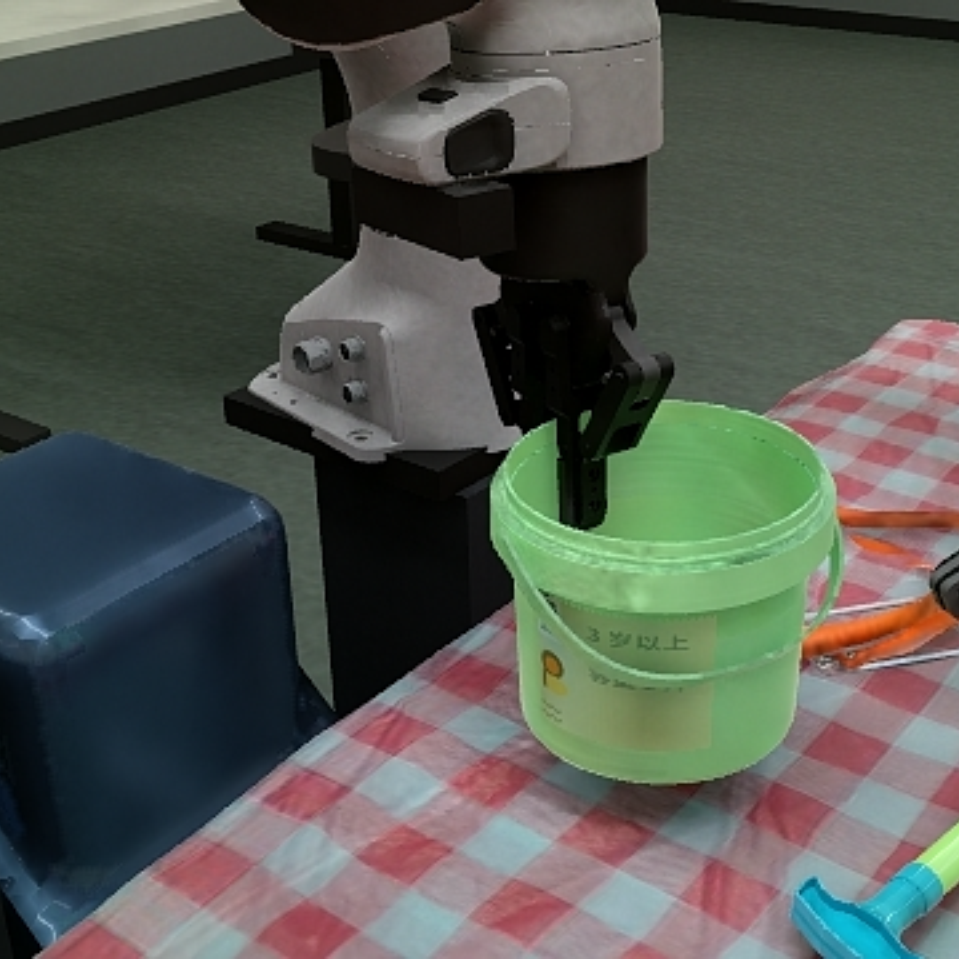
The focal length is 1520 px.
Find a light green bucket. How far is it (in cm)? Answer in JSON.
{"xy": [661, 622], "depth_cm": 60.1}
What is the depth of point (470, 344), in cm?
96.3
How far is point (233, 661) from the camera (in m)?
0.898
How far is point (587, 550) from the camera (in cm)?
59.2
